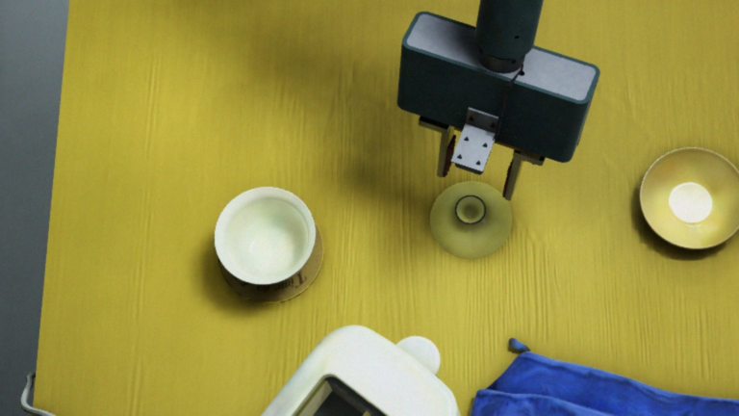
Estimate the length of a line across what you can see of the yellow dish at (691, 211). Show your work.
Physical size ≈ 9.5 cm
Endpoints: (688, 147), (688, 249)
Size in the image = 249 − 147 = 102 px
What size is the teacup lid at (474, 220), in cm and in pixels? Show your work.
Physical size ≈ 7.4 cm
Endpoints: (430, 220), (511, 220)
Size in the image = 511 − 430 = 81 px
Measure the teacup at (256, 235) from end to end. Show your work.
Physical size ≈ 9.0 cm
Endpoints: (213, 235), (315, 235)
Size in the image = 315 − 213 = 102 px
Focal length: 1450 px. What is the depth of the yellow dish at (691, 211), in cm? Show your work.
Distance = focal length × physical size / size in the image = 1450 × 9.5 / 102 = 135.0 cm
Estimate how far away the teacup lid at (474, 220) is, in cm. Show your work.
Distance = focal length × physical size / size in the image = 1450 × 7.4 / 81 = 132.5 cm
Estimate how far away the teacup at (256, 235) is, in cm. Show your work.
Distance = focal length × physical size / size in the image = 1450 × 9.0 / 102 = 127.9 cm
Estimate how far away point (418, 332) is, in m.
1.293
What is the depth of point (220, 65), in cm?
139.1
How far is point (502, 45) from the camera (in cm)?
109.6
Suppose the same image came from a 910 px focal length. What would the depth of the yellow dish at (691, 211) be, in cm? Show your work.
Distance = focal length × physical size / size in the image = 910 × 9.5 / 102 = 84.8 cm
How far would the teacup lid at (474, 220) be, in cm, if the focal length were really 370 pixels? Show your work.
Distance = focal length × physical size / size in the image = 370 × 7.4 / 81 = 33.8 cm
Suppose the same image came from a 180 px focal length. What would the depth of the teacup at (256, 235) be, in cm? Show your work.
Distance = focal length × physical size / size in the image = 180 × 9.0 / 102 = 15.9 cm
